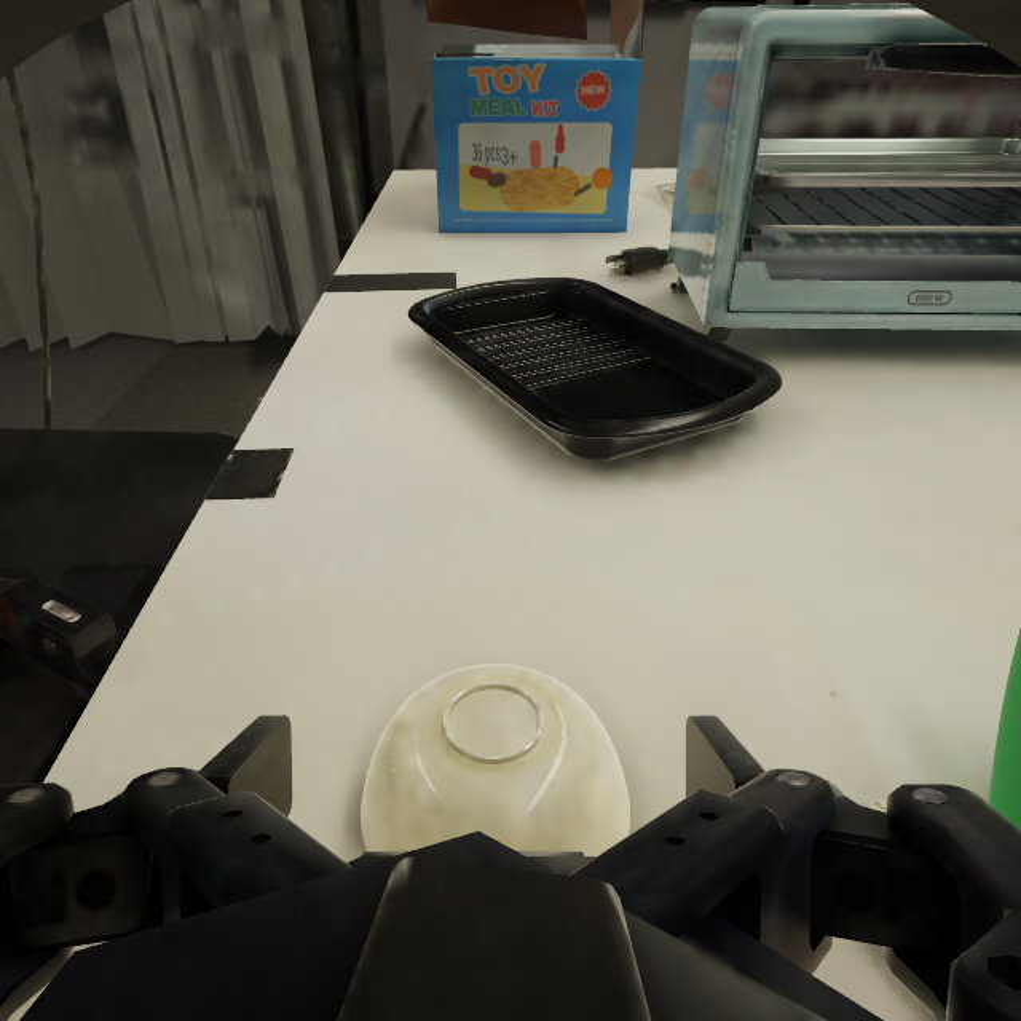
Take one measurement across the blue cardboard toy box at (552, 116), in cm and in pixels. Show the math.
Physical span ≈ 19.8 cm
Edges: (433, 116), (636, 116)
Span in the image = 636 - 433 = 203 px
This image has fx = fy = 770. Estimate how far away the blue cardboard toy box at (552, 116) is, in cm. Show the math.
Distance = focal length · physical span / span in the image = 770 · 19.8 / 203 = 75.1 cm
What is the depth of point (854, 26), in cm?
40.7
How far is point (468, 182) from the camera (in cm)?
78.2
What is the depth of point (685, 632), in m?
0.299
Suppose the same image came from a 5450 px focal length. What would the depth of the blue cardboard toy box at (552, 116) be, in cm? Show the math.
Distance = focal length · physical span / span in the image = 5450 · 19.8 / 203 = 531.6 cm
